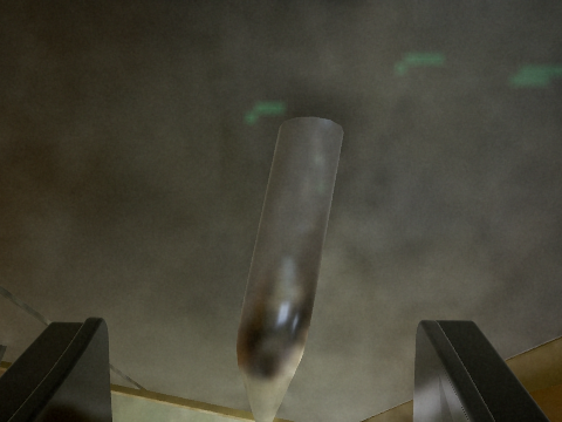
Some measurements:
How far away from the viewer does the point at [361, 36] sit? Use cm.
8.3 cm.
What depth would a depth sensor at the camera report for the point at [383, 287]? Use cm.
18.1 cm.
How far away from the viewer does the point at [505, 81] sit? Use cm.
8.5 cm.
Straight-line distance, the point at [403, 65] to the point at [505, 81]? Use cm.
1.2 cm.
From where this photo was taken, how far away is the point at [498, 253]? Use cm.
14.1 cm.
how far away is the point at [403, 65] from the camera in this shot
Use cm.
8.6 cm.
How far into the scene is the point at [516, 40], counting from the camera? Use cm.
7.8 cm.
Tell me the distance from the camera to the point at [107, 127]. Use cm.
12.1 cm.
